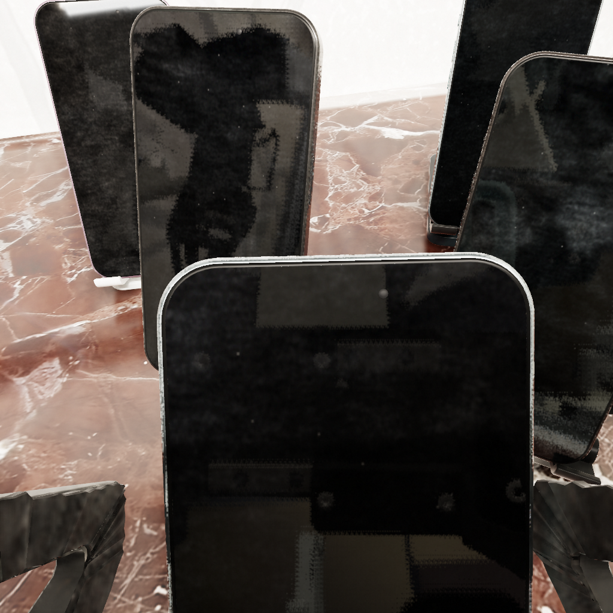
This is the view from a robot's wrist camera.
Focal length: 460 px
Relative to the gripper's current aim, how far over and up or down is pixel x=495, y=211? Measure in cm. Return JSON. Count left and up as positive.

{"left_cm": -6.5, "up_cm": 7.2}

How should I move, left or right, to get my gripper in line with pixel x=109, y=19? Return JSON.

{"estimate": "left"}

Which one, up or down in the camera frame, makes the tool point straight at pixel x=303, y=149? Return JSON.

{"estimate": "up"}

What is the forward (approach-axis) distance from the jaw tips to pixel x=495, y=211? Measure in cm. Return JSON.

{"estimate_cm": 7.8}

